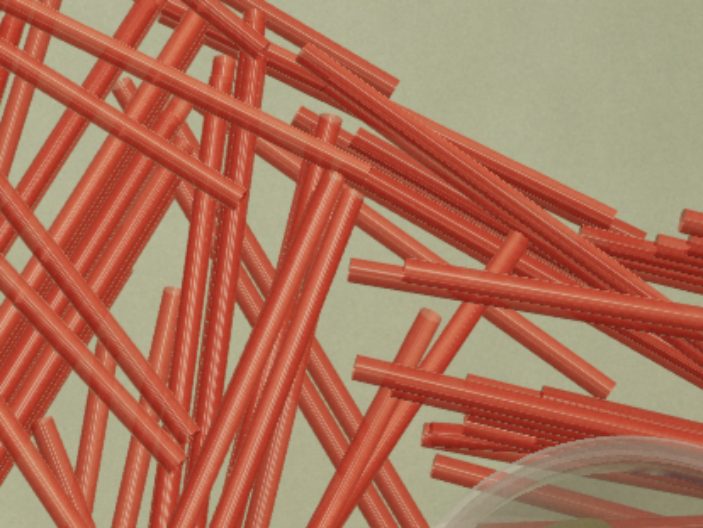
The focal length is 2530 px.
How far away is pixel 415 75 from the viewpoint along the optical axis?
604 millimetres

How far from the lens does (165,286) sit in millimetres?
577

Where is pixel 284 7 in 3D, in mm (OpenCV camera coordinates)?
(-16, -61, 605)

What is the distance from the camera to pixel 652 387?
586mm

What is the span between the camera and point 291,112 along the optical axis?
1.955 feet

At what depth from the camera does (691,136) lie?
1.999 feet

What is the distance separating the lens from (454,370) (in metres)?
0.58

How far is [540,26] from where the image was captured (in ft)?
2.01

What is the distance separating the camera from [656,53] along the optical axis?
2.019ft

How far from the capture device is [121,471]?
560mm

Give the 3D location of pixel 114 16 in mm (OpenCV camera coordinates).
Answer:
(-56, -59, 598)
